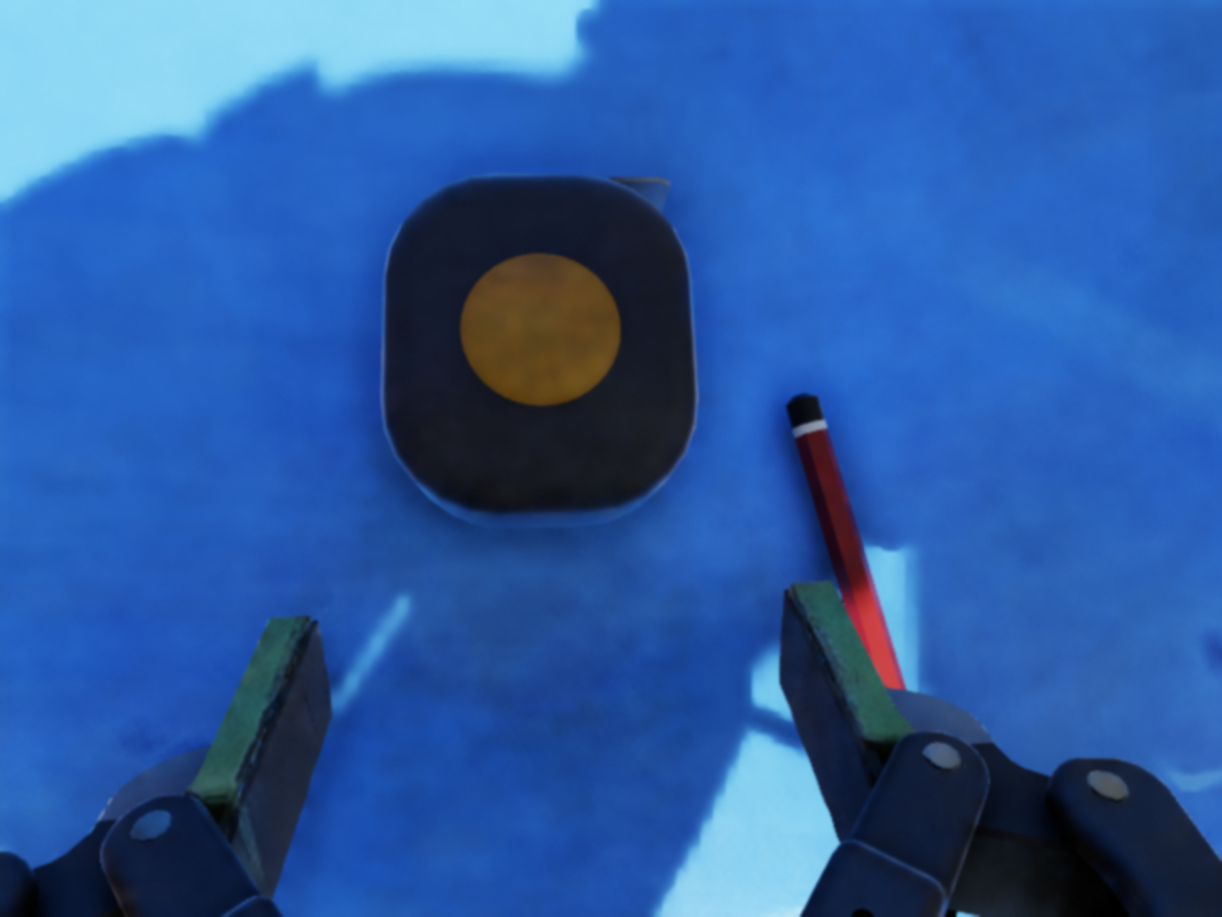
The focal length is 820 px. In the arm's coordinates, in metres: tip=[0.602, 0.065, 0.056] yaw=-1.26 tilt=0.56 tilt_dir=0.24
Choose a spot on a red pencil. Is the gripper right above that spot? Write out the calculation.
Red pencil: at (842, 532)
Going straight down, the gripper lands at: (552, 602)
Offset right in the picture ≈ 0.062 m
Offset up in the picture ≈ 0.011 m
Picture right, in the arm's axes = (cos(yaw), sin(yaw)) = (cos(-1.26), sin(-1.26)) = (0.306, -0.952)
Picture up, in the arm's axes = (-sin(yaw), cos(yaw)) = (0.952, 0.306)
Move = offset right * picture right + offset up * picture up = 0.062 * (0.306, -0.952) + 0.011 * (0.952, 0.306) = (0.029, -0.056) m
Goal = tip + move = (0.602, 0.065) + (0.029, -0.056) = (0.631, 0.009) m
Length of the move = sqrt(0.029^2 + (-0.056)^2) = 0.063 m
Lined up (within 0.02 m)? 0.063 >= 0.02, so no
